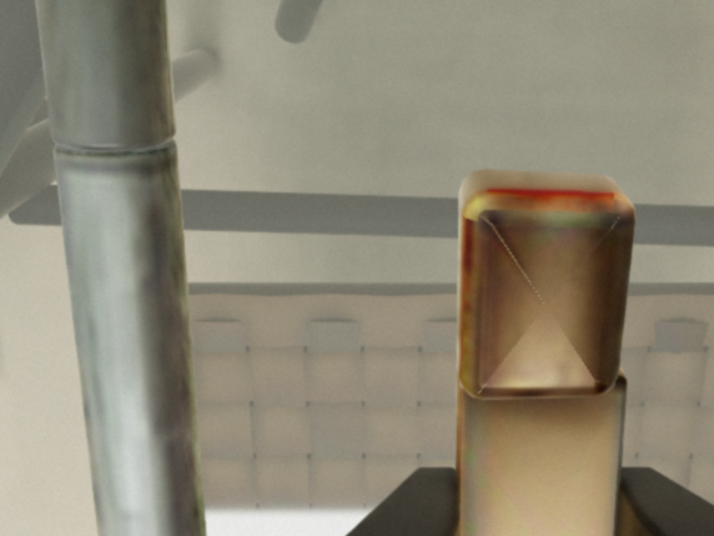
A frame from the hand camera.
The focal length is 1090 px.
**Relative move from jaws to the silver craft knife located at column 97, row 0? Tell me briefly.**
4.1cm to the left, 5.0cm up and 1.1cm forward, gripper frame.

